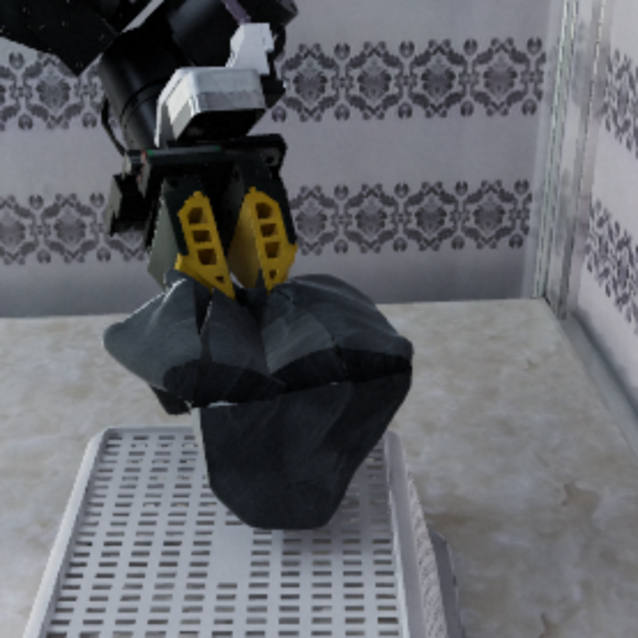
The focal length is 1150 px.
Next, the distance between the point at (411, 169) and the point at (484, 120).
A) 0.115 meters
B) 0.082 meters
B) 0.082 meters
How much is the distance from the point at (424, 254) to the point at (17, 618)?
A) 0.969 meters
B) 0.624 meters
B) 0.624 meters
How far back from the lens is the point at (424, 254)?
A) 3.315 meters
B) 1.984 meters
C) 0.711 meters
D) 1.188 meters
D) 1.188 meters
Which one is closer up, the point at (519, 482) or the point at (484, 120)?
A) the point at (484, 120)
B) the point at (519, 482)
B) the point at (519, 482)
The point at (411, 169) or the point at (12, 623), farther from camera?
A) the point at (411, 169)
B) the point at (12, 623)
A) the point at (411, 169)
The point at (381, 141) and the point at (17, 618): which one is nearer to the camera?
A) the point at (381, 141)
B) the point at (17, 618)
B) the point at (17, 618)
